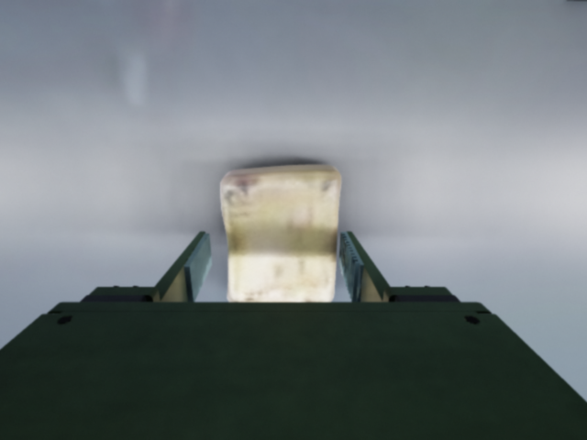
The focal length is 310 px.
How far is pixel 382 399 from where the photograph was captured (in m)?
0.075

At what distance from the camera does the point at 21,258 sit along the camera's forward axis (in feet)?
0.752

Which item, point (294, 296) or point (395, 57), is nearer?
point (395, 57)

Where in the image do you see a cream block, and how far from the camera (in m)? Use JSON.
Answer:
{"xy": [286, 217], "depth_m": 0.196}

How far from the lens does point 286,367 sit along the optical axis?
8.4cm

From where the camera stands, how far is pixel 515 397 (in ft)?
0.252

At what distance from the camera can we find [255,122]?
202 mm

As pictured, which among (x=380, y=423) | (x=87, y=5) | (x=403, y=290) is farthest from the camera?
(x=87, y=5)

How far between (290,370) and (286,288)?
0.436 feet

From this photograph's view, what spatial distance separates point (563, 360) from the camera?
27.3 cm

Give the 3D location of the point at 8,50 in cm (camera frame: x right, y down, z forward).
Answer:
(-17.2, -10.2, 18.4)

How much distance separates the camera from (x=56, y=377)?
0.079m

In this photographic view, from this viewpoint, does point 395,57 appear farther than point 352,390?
Yes

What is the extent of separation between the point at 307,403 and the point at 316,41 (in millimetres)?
188

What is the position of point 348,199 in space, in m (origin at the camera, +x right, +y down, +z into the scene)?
(0.038, -0.014, 0.221)

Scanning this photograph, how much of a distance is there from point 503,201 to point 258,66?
0.624ft

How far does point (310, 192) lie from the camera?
0.191 meters
